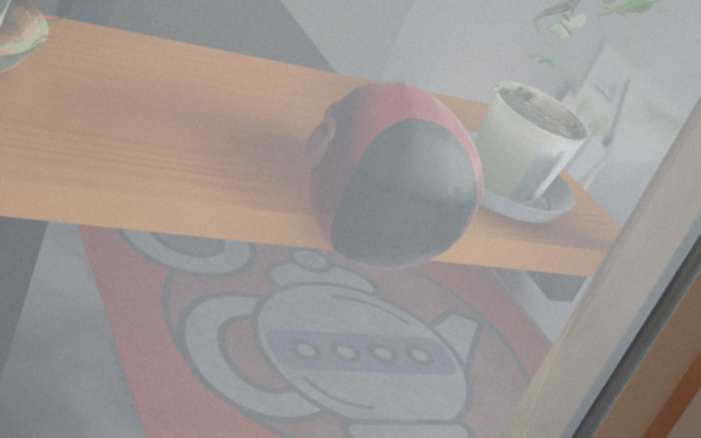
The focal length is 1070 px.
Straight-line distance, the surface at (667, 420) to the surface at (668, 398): 2.0 cm.
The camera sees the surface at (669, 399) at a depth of 100.6 cm.
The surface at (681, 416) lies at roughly 99.3 cm from the camera.
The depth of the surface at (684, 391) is 99.2 cm.
